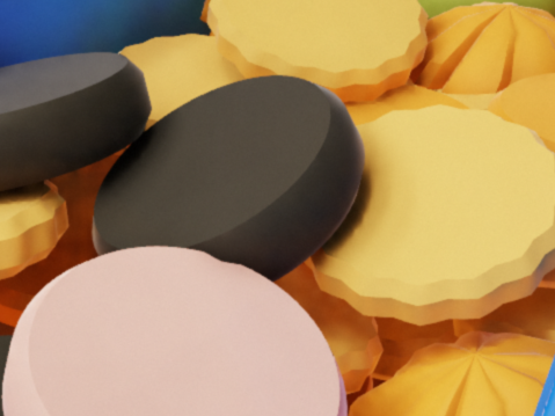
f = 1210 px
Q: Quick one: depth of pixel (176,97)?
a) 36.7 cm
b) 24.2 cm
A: b) 24.2 cm
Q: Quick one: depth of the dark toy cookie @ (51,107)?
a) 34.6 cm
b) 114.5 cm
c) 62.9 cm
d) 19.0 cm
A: d) 19.0 cm
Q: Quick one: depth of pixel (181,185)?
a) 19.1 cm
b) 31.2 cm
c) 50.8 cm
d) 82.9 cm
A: a) 19.1 cm
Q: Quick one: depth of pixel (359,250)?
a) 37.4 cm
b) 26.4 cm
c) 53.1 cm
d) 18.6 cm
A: d) 18.6 cm
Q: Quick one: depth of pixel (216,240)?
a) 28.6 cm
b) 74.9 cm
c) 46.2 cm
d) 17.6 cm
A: d) 17.6 cm
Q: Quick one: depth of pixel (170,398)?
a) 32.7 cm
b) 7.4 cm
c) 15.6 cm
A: c) 15.6 cm
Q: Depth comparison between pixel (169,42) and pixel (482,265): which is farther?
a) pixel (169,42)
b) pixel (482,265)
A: a) pixel (169,42)
